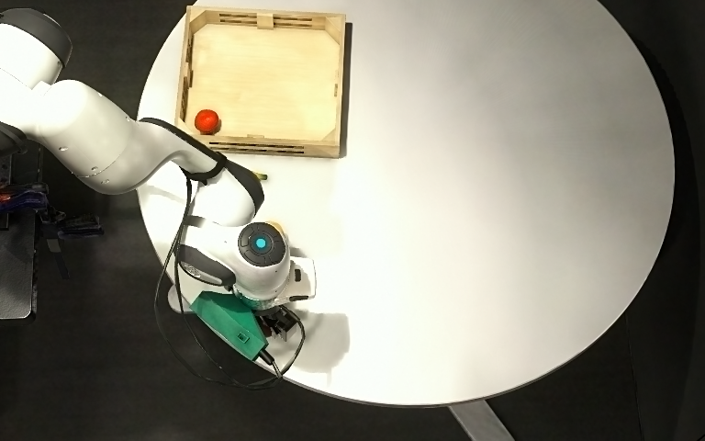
Prompt: When you look at this photo, can you tell me which of the two, pixel (92, 344) or pixel (383, 332), is positioned farther away from the camera that took it? Tell me briefly.
Response: That would be pixel (92, 344).

Prompt: Which one is less deep in the scene, pixel (156, 87) or pixel (607, 412)? Tell me briefly.
Response: Pixel (156, 87), by the look of it.

Prompt: Tell me the distance between pixel (383, 332) and pixel (607, 412). (Unit: metres) Tell me briefly.
Response: Around 0.95m.

Prompt: How far back from the lens is pixel (331, 404)? (Unit: metres) Tell me briefly.
Response: Roughly 3.00m from the viewpoint.

Prompt: Please report the distance between the lens and pixel (290, 214). (Unit: metres) Tell me briefly.
Response: The camera is 2.37m from pixel (290, 214).

Prompt: What's the camera's distance to pixel (312, 360)? (Unit: metres) Tell me briefly.
Response: It's 2.25m away.

